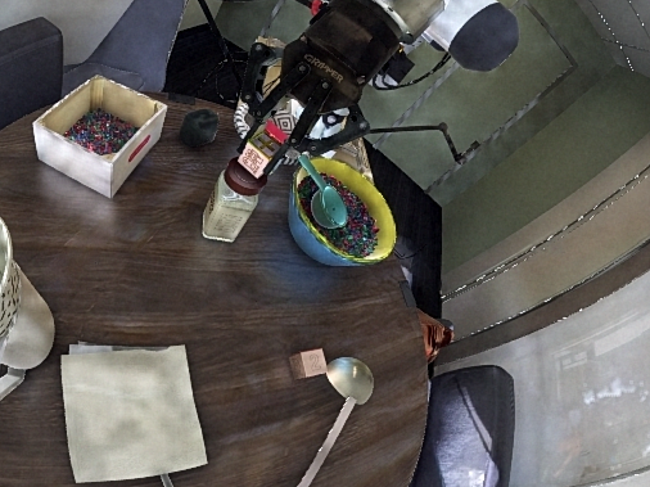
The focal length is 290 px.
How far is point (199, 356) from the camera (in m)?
0.267
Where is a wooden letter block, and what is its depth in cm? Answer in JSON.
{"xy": [258, 157], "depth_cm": 26.5}
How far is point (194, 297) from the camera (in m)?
0.298
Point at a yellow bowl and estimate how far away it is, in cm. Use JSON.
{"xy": [380, 206], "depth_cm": 46.4}
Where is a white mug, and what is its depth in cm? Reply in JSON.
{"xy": [37, 330], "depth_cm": 14.6}
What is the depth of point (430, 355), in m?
0.767
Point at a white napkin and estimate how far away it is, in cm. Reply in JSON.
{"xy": [121, 407], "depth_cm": 18.7}
